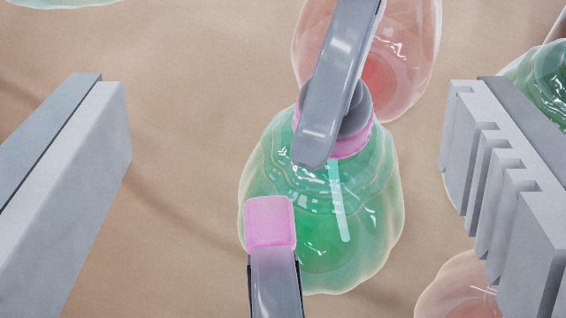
**Question:** how far is the spot at (208, 258) off the gripper centerline, left or right? Reply in plain English.
**Answer:** 4.5 centimetres left to line up with the spot at (208, 258).

**Question:** how far is the spot at (149, 240) off the gripper centerline, left or right? Reply in plain English.
**Answer:** 8.0 centimetres left to line up with the spot at (149, 240).

**Question:** how far is the spot at (325, 104) off the gripper centerline, left or right? Reply in plain English.
**Answer:** 1.2 centimetres right to line up with the spot at (325, 104).

**Question:** Along the line the hand is pointing, how far ahead of the fingertips does the spot at (149, 240) lie? Reply in plain English.
**Answer:** The spot at (149, 240) is 22.0 centimetres ahead.

**Question:** Approach-axis distance from fingertips to the spot at (208, 258), please. Reply in plain English.
**Answer:** The spot at (208, 258): 21.1 centimetres.

